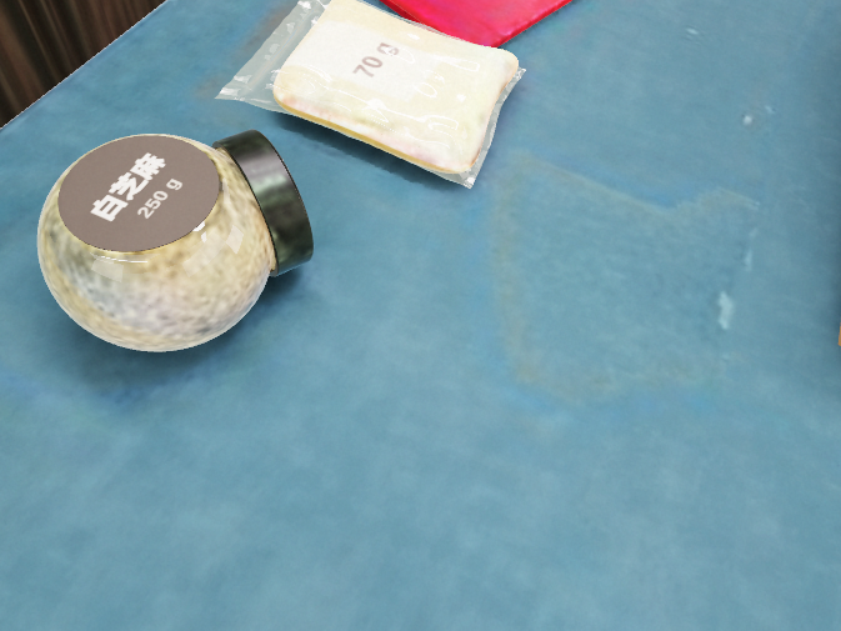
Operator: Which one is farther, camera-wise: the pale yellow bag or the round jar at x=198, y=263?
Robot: the pale yellow bag
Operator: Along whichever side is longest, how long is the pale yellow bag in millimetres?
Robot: 154 millimeters
